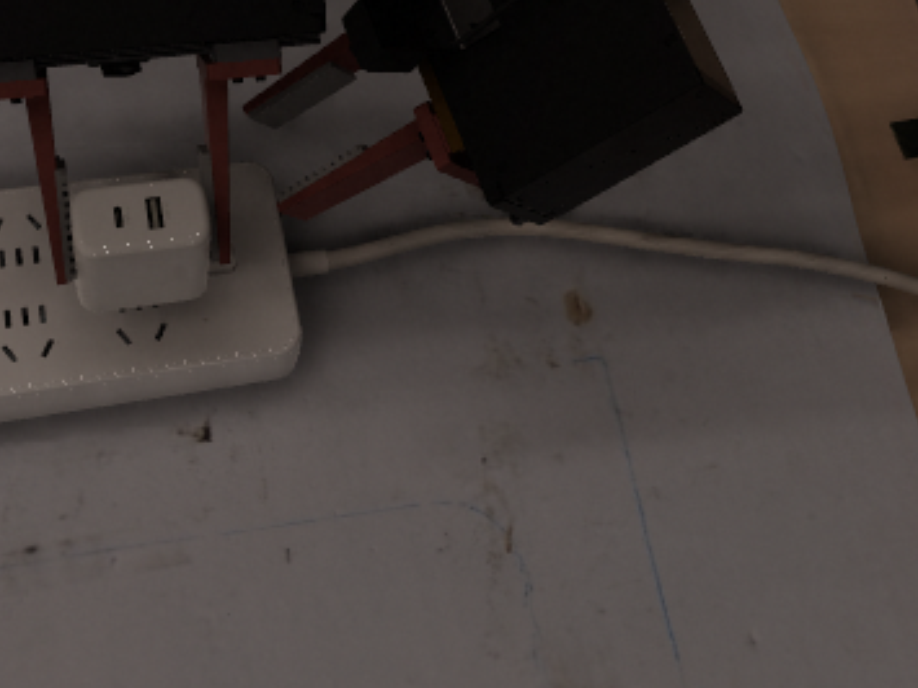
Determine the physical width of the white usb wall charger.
About 4.6 cm
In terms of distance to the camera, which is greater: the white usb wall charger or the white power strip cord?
The white power strip cord
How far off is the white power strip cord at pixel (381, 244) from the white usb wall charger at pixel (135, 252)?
About 13.5 cm
